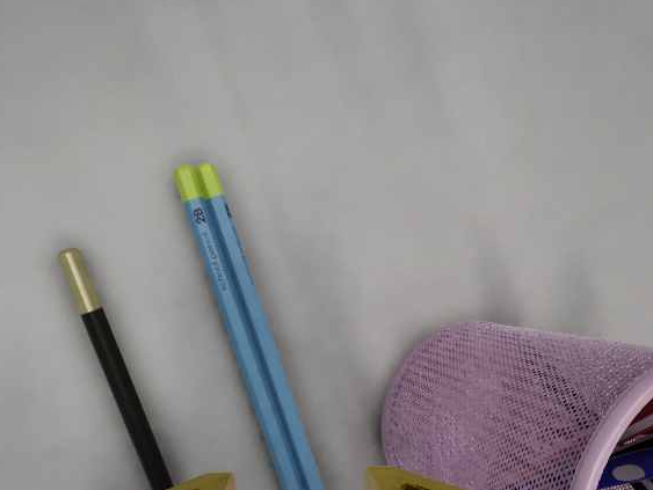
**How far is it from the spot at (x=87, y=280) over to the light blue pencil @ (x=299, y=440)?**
9 centimetres.

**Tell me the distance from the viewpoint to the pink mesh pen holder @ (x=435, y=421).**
16 centimetres.

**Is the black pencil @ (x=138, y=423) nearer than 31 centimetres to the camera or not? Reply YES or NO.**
YES.

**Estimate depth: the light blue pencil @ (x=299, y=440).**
17 centimetres.

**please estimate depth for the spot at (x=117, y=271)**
16 centimetres.

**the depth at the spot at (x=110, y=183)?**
16 centimetres.

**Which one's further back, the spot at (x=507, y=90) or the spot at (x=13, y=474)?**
The spot at (x=507, y=90).

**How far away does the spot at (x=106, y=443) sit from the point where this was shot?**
16 centimetres.

